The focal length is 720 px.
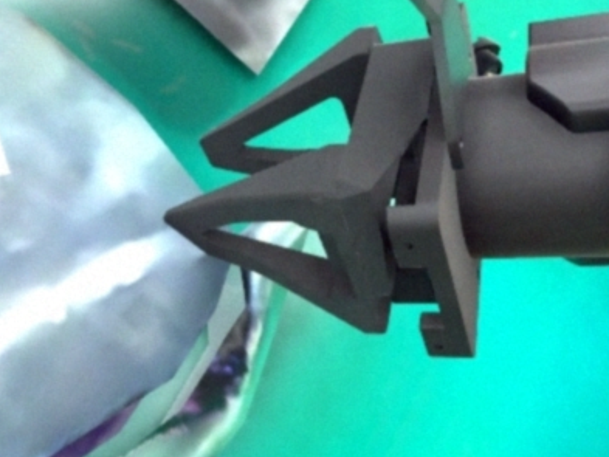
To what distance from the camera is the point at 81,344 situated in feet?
0.64

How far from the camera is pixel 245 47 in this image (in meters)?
0.38

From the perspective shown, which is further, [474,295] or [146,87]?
[146,87]

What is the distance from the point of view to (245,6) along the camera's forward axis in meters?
0.40

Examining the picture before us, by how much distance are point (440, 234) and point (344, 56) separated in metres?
0.08

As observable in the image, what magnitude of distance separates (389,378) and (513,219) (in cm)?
14.3

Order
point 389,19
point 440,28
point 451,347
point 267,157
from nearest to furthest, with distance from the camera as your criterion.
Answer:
1. point 440,28
2. point 451,347
3. point 267,157
4. point 389,19

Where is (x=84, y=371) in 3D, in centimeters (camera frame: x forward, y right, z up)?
(19.5, -5.9, -3.8)

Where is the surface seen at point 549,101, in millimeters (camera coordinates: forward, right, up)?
(189, 65, 34)

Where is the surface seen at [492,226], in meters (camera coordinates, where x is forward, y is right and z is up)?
(0.204, 0.053, 0.001)

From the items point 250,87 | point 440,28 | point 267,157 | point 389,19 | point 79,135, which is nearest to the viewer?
point 440,28

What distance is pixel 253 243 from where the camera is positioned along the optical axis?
9.62 inches

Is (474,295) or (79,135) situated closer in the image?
(474,295)

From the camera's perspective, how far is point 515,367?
0.36 meters

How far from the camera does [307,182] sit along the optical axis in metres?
0.20

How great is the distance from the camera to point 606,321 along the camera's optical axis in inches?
16.44

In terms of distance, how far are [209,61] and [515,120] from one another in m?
0.21

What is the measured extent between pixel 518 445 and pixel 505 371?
3.6cm

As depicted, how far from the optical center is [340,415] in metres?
0.30

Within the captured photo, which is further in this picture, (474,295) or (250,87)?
(250,87)

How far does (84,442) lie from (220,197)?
3.86 inches

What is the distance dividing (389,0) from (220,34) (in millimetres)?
160

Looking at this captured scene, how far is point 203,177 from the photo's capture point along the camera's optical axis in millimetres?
330
